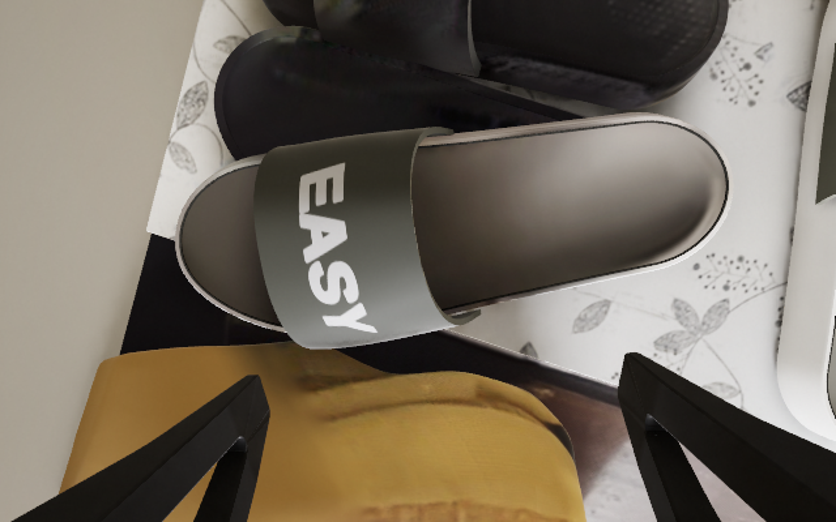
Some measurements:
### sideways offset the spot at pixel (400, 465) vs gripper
Roughly 14 millimetres left for the spot at pixel (400, 465).

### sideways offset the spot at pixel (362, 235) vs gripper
Roughly 29 millimetres left for the spot at pixel (362, 235).

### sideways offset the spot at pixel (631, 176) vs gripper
Roughly 103 millimetres right for the spot at pixel (631, 176).

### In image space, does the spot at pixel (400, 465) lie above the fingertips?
No.

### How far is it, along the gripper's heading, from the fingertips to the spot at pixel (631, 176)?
About 144 millimetres along the axis.

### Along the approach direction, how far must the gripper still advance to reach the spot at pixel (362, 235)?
Still 82 millimetres.

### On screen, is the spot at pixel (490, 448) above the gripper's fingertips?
No.

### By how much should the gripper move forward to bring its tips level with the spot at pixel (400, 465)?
Around 46 millimetres to go.

